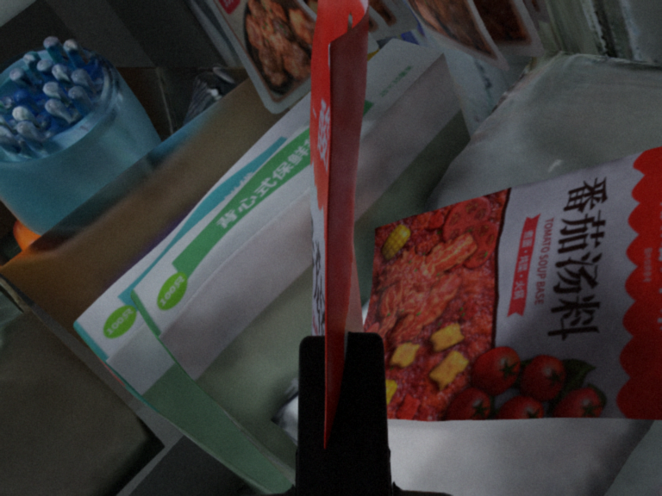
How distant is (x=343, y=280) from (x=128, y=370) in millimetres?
388

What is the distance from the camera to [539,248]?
1.181ft

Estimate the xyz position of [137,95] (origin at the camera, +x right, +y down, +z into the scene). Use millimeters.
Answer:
(-238, -188, 856)

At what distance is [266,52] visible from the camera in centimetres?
42.1

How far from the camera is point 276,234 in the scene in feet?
1.357

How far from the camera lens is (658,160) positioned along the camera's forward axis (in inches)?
13.59

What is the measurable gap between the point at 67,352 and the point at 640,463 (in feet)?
1.280

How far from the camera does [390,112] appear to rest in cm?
44.0

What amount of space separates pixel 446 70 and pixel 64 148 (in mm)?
269

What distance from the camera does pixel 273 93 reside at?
1.473 feet

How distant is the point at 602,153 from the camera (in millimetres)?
442

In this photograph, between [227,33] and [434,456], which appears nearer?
[434,456]

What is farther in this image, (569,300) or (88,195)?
(88,195)

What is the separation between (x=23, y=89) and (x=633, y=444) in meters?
0.435

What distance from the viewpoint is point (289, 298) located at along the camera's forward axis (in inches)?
17.55

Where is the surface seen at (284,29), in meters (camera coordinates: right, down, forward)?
(-0.026, -0.120, 0.384)

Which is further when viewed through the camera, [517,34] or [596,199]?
[596,199]
